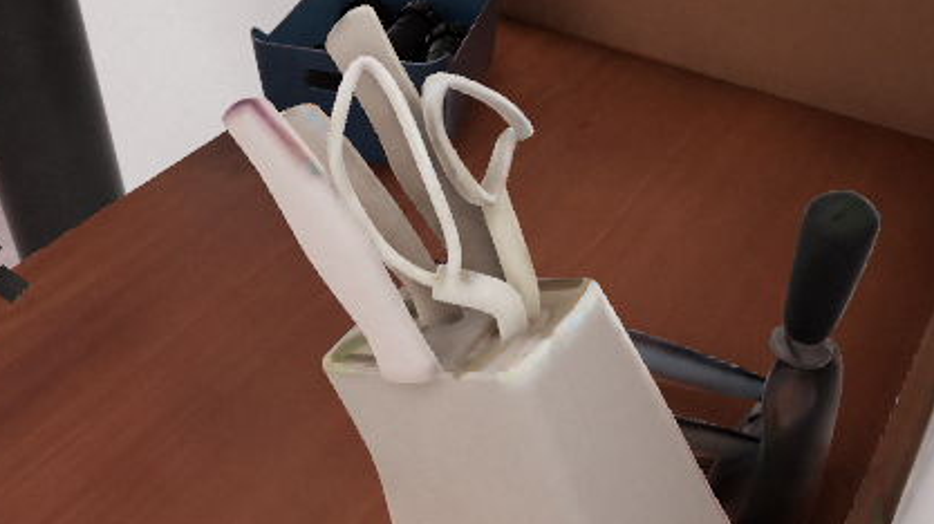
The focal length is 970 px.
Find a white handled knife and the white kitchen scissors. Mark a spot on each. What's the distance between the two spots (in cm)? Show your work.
White handled knife: at (393, 341), depth ≈ 36.7 cm
White kitchen scissors: at (520, 307), depth ≈ 37.0 cm
Gap in the image plane ≈ 5.0 cm
Depth gap = 37.0 - 36.7 = 0.3 cm
Total distance = sqrt(gap in the image plane^2 + depth gap^2) = sqrt(5.0^2 + 0.3^2) = 5.0 cm
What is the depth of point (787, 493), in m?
0.490
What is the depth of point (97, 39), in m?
1.532
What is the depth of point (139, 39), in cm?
146.4
